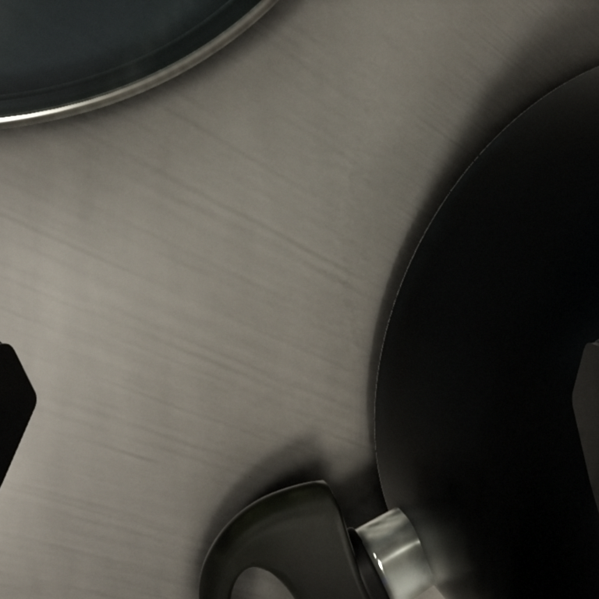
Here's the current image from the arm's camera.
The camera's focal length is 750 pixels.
| the spot at pixel (x=122, y=362) forward separation from the gripper tips along the gripper's axis (centimeters) | 8 |
| the spot at pixel (x=122, y=362) L-R distance from jaws (centimeters; positive means right) | -7 |
| the spot at pixel (x=331, y=557) distance (gripper tips) (centimeters) | 16 |
| required lateral move for the spot at pixel (x=427, y=7) | right |
